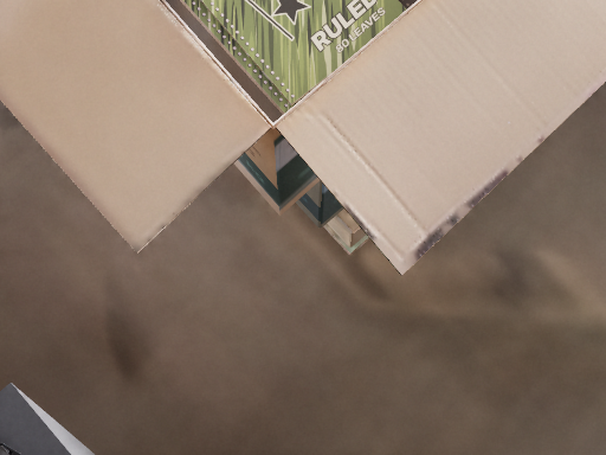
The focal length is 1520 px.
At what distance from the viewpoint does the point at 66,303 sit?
6.704 feet

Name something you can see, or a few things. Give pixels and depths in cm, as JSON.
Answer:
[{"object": "green notebook", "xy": [237, 53], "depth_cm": 144.5}, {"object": "open cardboard box", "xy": [406, 113], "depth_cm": 136.7}]

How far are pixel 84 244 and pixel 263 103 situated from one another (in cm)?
65.7

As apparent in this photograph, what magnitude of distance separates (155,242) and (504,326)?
0.485 meters

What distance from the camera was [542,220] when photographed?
207.4 cm

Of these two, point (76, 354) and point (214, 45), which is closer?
point (214, 45)

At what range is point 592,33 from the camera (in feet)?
4.582

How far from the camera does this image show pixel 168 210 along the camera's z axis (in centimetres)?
136.9

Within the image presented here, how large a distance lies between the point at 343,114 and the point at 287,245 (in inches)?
28.29

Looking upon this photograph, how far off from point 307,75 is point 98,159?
21.2 cm

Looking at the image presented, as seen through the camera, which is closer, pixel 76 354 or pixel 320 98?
pixel 320 98

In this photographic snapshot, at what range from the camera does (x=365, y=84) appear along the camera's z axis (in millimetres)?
1365

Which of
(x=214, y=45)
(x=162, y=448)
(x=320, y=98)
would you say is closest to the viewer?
(x=320, y=98)

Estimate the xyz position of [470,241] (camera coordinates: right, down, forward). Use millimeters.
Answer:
(228, 19, 2066)

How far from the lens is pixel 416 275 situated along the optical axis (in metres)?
2.054

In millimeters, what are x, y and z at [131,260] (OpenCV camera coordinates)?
(-232, 44, 2059)

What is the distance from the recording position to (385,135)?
136.2cm

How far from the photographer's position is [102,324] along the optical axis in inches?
80.17
